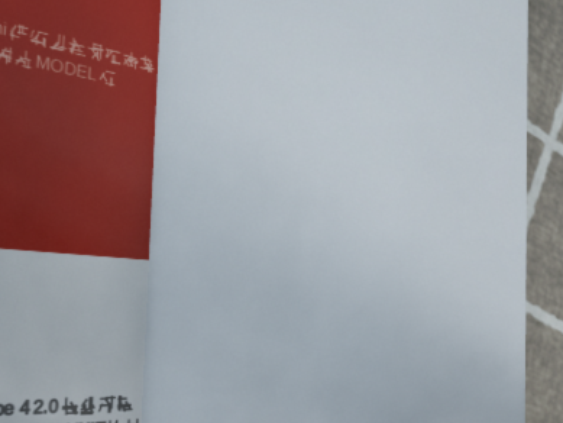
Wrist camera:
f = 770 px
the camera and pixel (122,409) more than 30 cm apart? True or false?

False

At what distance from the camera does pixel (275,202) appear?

11.8 cm

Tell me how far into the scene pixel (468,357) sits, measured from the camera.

12.5 cm

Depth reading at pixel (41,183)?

10.3 cm

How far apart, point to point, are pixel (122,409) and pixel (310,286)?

3.3 cm

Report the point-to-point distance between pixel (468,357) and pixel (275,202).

4.1 cm

